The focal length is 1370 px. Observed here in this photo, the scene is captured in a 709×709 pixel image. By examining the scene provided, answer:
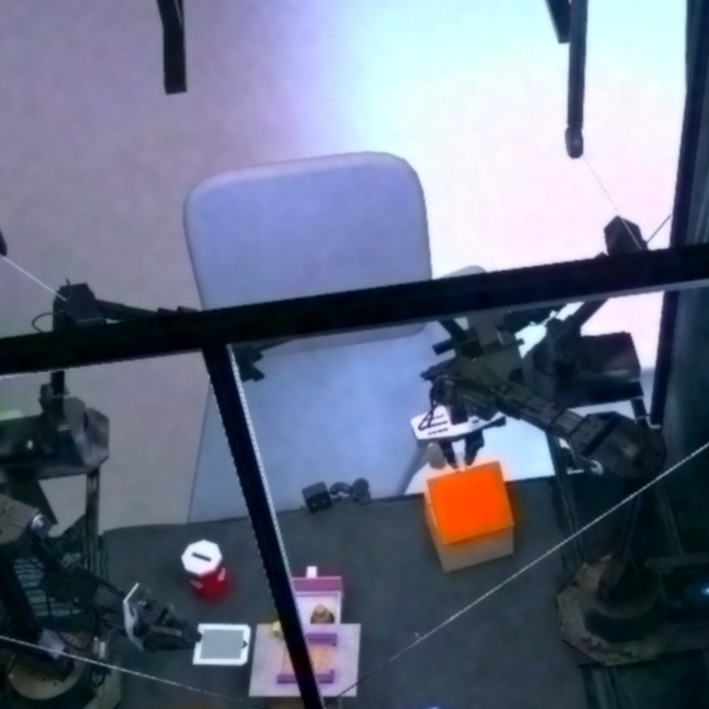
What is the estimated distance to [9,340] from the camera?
1.038 metres

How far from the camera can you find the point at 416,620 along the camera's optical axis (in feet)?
7.582

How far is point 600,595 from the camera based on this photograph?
217.4cm

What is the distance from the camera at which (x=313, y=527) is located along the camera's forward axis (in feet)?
8.066

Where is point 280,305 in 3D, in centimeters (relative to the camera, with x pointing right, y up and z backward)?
(-5.5, 3.6, -103.5)

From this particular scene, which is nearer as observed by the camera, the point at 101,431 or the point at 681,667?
the point at 681,667

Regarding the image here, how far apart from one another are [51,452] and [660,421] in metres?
1.111

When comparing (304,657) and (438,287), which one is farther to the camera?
(304,657)

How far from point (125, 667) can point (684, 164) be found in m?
1.226

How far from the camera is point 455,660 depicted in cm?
225.2

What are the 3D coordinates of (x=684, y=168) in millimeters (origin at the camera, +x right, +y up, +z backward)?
(473, 266, -1958)

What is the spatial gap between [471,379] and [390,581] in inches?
18.48

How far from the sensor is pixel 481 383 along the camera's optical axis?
207.5cm

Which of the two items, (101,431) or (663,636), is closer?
(663,636)

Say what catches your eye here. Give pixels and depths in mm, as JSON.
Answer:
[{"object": "pane", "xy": [210, 650], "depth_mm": 2144}]

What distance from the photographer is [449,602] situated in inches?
91.66

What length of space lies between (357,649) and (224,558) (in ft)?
1.200

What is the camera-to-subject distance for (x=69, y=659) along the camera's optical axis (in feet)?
7.096
